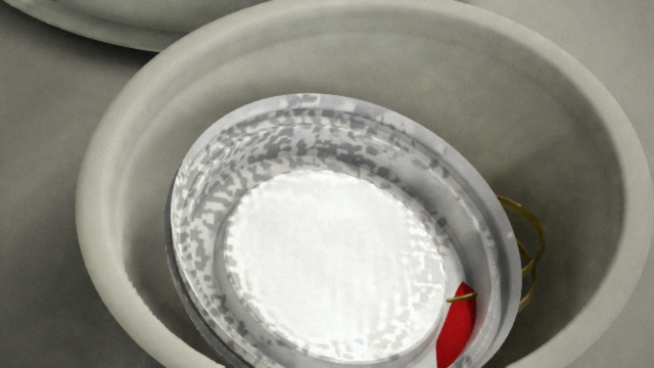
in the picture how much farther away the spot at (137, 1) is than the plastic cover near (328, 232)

8.8 cm.

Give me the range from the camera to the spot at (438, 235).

55.9 cm.

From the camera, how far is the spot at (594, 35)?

64.5 cm.

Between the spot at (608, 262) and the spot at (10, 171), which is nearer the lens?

The spot at (608, 262).

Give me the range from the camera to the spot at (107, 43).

64.5 cm.

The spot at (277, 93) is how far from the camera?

58.6 cm.

